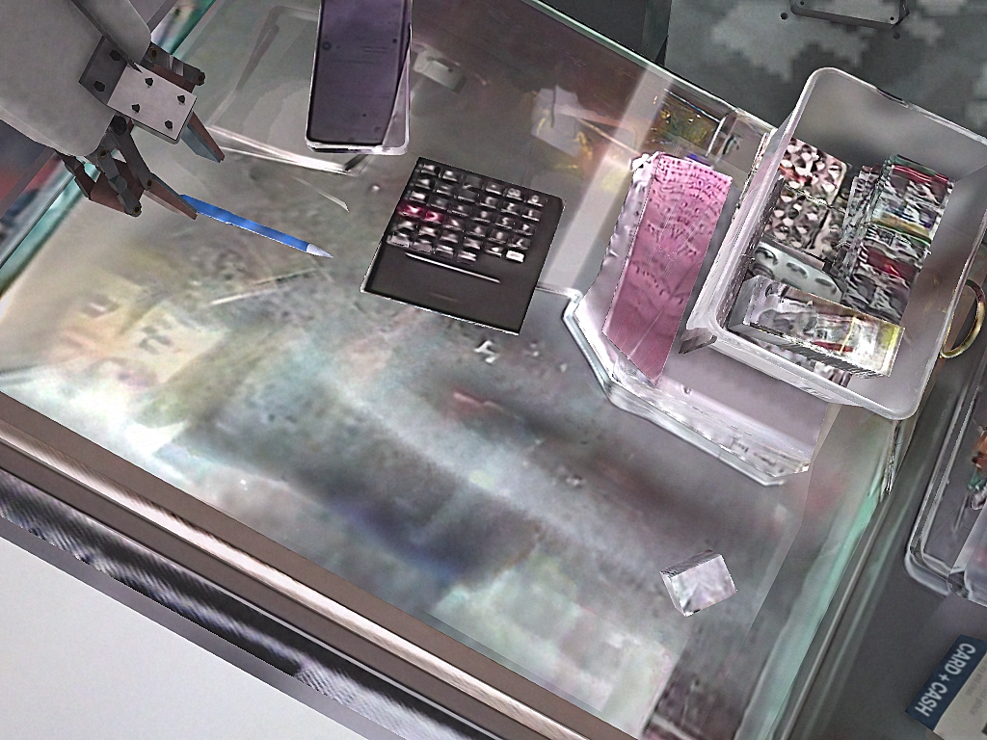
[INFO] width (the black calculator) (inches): 5
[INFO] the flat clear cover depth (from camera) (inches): 19
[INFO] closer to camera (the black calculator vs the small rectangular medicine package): small rectangular medicine package
